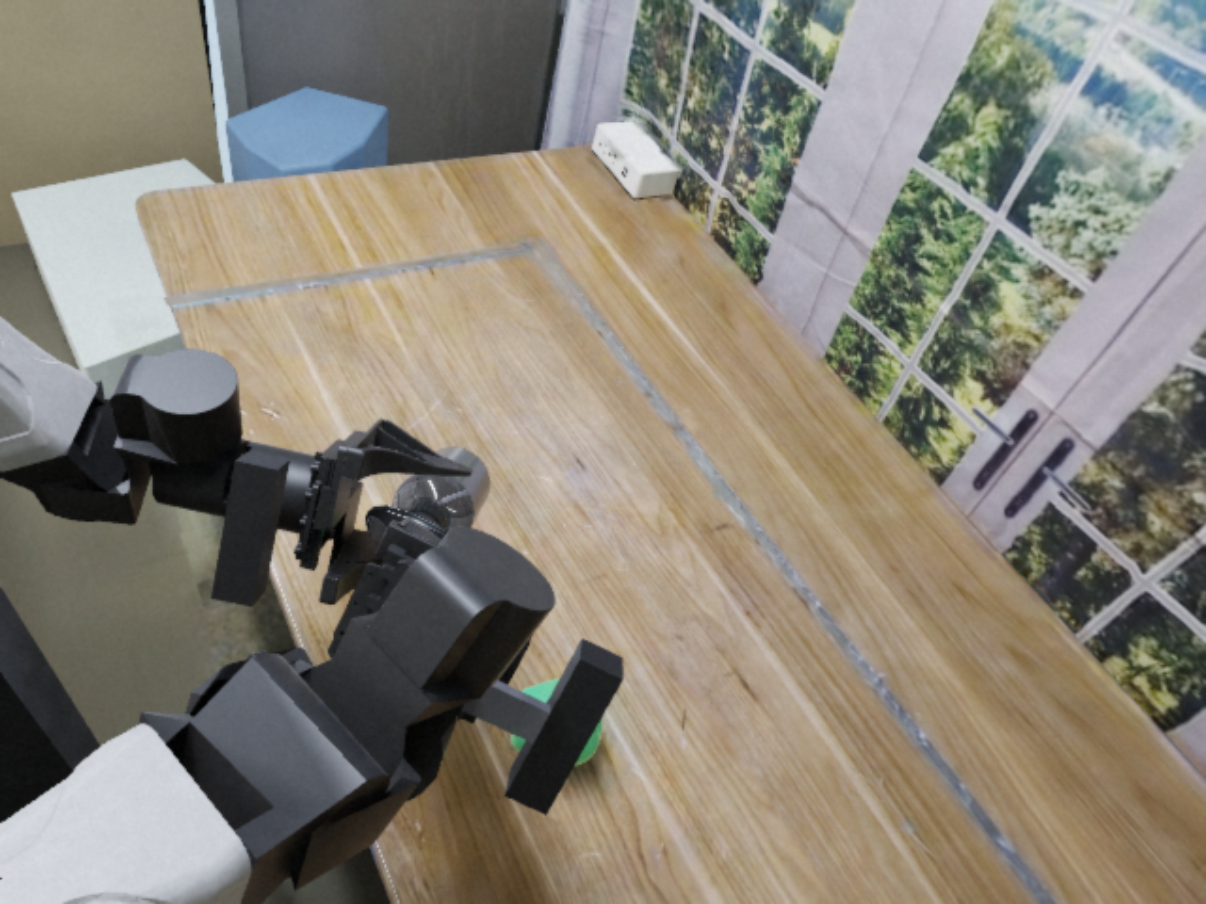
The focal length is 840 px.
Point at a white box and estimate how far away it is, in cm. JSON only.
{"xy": [641, 157], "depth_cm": 127.6}
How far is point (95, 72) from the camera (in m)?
1.948
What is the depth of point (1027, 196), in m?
0.830
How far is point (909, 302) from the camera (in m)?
0.988
